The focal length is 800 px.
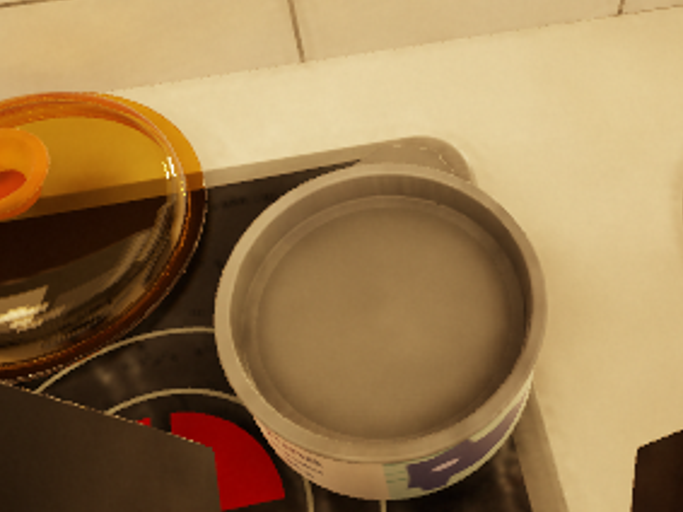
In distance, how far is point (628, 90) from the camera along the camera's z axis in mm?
221

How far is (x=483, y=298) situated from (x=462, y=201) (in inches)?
0.88

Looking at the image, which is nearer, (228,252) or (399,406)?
(399,406)

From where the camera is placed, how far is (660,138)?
0.211m

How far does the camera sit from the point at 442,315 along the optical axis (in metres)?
0.164

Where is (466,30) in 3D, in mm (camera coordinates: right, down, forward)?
(38, -68, 235)

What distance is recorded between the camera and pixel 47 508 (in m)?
0.060

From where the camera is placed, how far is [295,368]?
16.2 centimetres

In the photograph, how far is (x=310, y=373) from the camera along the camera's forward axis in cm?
16.2

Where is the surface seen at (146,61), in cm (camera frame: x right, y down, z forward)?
(-5.5, -5.6, 23.3)

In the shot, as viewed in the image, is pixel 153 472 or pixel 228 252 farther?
pixel 228 252

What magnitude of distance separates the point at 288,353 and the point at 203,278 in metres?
0.044

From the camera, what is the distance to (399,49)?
238mm

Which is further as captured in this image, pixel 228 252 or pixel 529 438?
pixel 228 252

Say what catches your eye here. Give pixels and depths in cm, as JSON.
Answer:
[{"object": "round grey container", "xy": [351, 358], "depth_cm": 16.2}]

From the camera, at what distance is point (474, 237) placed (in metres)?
0.173

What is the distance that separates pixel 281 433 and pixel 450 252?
0.053m

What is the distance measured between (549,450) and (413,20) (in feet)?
0.421
